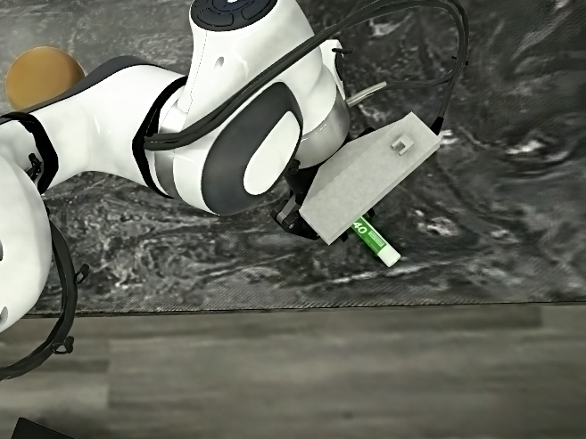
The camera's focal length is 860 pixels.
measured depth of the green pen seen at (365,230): 36.8 inches.
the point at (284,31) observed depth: 25.1 inches.
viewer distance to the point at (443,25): 39.2 inches.
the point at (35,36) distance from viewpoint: 41.2 inches.
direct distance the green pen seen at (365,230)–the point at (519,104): 8.9 inches.
